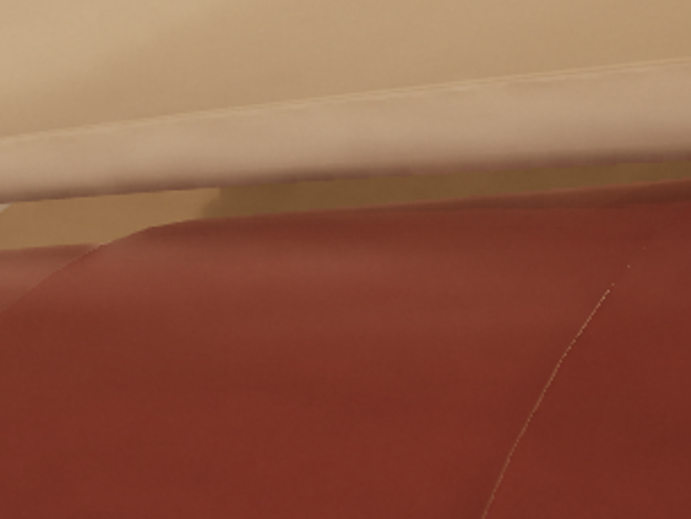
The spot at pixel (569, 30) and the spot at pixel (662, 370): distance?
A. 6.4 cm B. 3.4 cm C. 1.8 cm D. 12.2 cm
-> B. 3.4 cm
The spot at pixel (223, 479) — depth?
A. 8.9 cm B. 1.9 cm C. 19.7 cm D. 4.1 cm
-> A. 8.9 cm
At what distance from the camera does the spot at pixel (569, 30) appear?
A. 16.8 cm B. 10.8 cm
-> B. 10.8 cm
